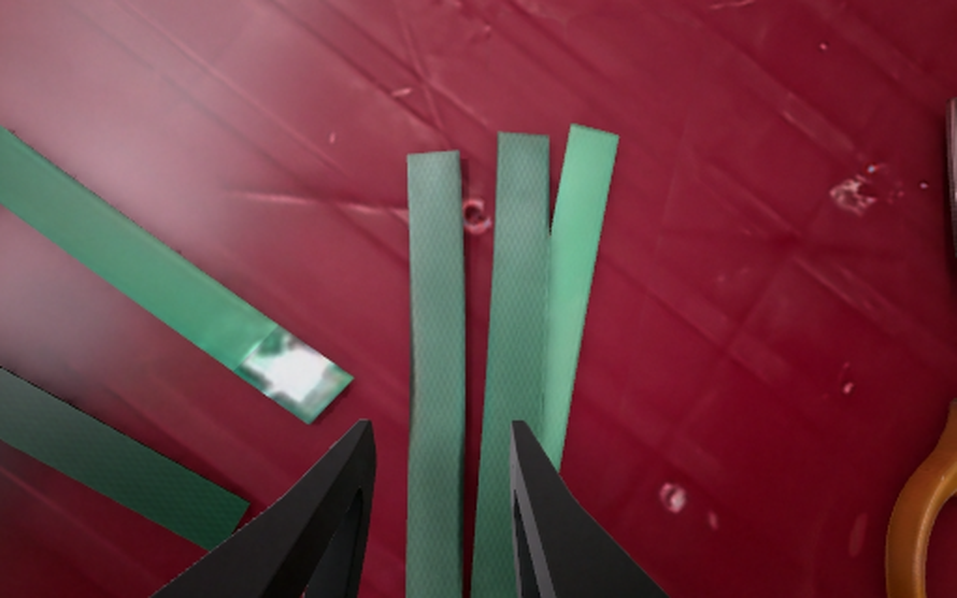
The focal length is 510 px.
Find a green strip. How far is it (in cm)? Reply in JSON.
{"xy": [436, 204], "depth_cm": 15.1}
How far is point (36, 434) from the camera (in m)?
0.133
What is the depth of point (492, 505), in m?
0.145
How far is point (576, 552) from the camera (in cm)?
7.0
